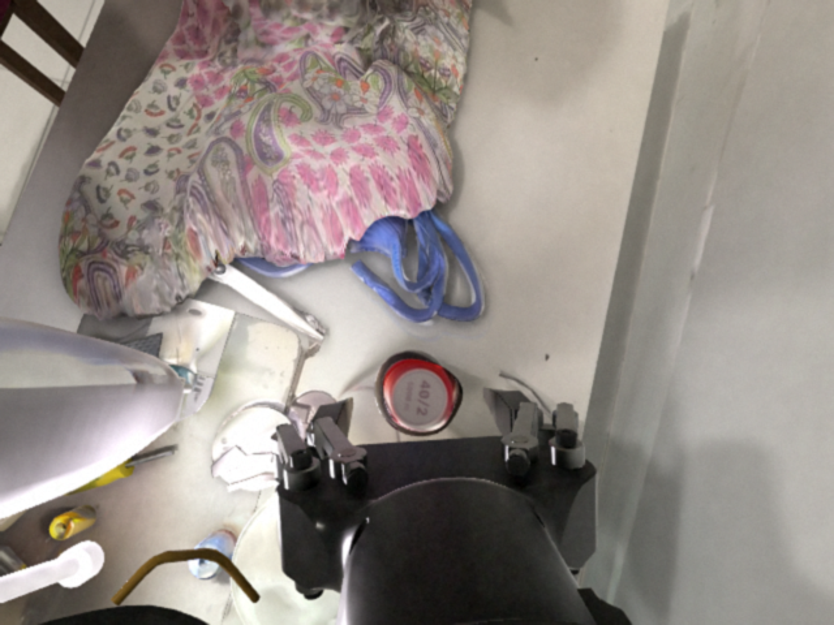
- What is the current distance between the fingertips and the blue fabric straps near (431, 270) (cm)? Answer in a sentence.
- The blue fabric straps near (431, 270) are located 12.3 cm from the end effector's fingertips.
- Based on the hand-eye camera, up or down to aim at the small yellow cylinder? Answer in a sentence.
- For the fingers to point right at the small yellow cylinder, the wrist-cam view says move down.
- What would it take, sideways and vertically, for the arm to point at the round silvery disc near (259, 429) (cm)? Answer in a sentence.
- To center the round silvery disc near (259, 429) on the tool axis, the gripper moves 11.9 cm left and 5.0 cm down.
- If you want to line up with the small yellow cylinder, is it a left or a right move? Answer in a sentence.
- Aligning the TCP with the small yellow cylinder requires a shift to the left.
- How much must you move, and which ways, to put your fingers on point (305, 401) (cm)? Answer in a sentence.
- Relative to the jaws and in their own frame, point (305, 401) is 8.6 cm left, 3.2 cm down and 9.2 cm forward.
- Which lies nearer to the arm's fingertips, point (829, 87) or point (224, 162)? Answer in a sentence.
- Of point (829, 87) and point (224, 162), the fingers are closer to point (224, 162).
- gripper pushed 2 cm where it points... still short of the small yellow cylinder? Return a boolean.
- True
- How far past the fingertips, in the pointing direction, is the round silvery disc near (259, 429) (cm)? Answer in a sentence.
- To be level with the round silvery disc near (259, 429), the gripper must still advance 8.2 cm.
